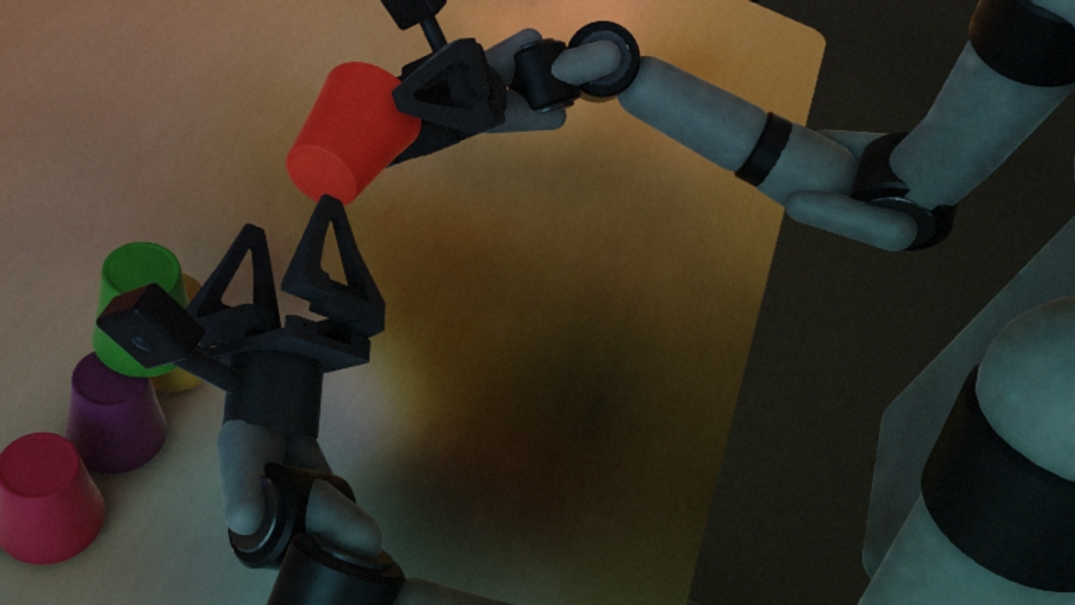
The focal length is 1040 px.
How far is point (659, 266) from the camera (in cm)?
110.5
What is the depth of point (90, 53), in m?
1.08
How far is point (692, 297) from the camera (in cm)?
109.0
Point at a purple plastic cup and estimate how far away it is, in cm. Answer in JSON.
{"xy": [122, 426], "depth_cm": 78.1}
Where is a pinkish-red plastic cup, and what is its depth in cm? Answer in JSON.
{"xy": [55, 471], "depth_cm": 72.3}
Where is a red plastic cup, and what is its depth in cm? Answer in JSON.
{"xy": [347, 121], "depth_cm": 69.9}
